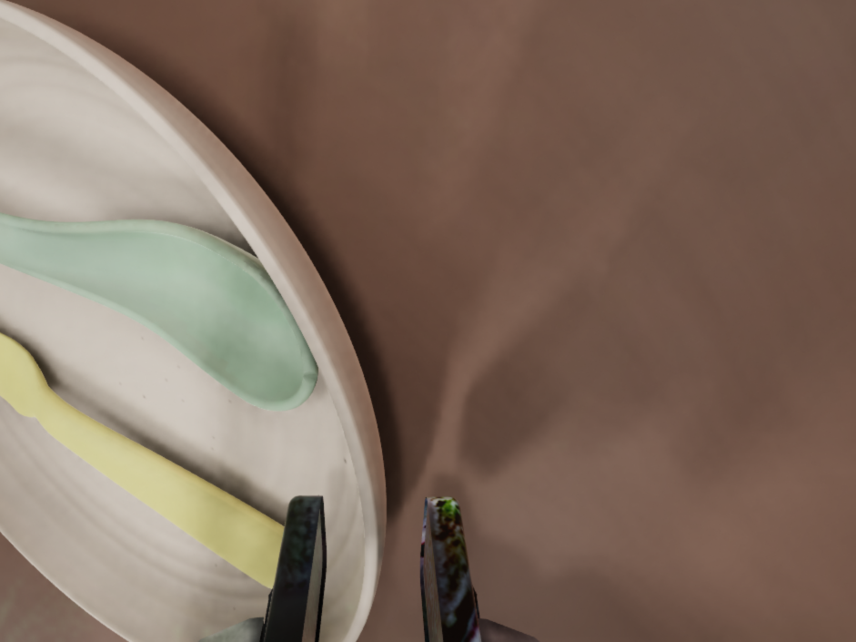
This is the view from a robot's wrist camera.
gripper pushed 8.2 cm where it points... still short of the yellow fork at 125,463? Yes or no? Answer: No
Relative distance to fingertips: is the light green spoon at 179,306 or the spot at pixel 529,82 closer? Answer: light green spoon at 179,306
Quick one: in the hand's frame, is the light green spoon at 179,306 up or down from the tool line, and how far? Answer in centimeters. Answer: up by 3.2
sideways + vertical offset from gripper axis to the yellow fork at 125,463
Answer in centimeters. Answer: left by 7.5 and down by 2.5
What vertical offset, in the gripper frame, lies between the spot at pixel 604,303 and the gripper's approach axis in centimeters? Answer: up by 5.0
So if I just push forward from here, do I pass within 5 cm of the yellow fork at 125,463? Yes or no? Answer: No
